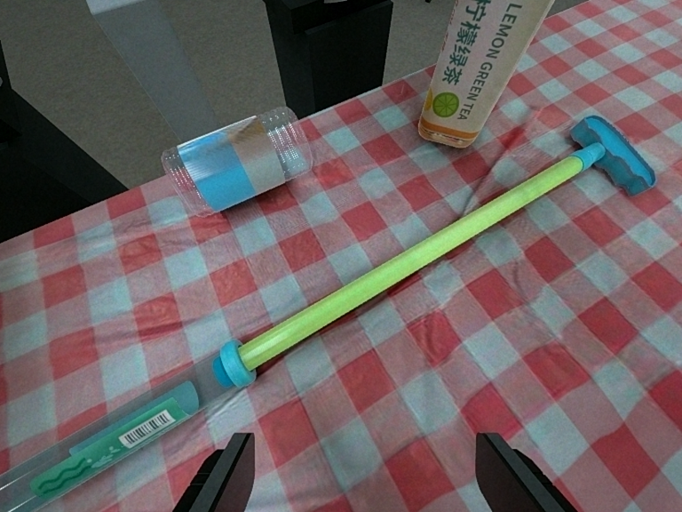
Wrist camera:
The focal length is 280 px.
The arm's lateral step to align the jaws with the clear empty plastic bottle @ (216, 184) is four inches left.
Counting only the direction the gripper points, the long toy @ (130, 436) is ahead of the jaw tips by two inches.
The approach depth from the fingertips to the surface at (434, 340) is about four inches.
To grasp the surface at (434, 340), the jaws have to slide right.
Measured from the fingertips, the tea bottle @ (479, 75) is ten inches away.
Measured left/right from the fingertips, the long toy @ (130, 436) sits five inches left.
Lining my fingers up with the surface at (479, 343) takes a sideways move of four inches right.
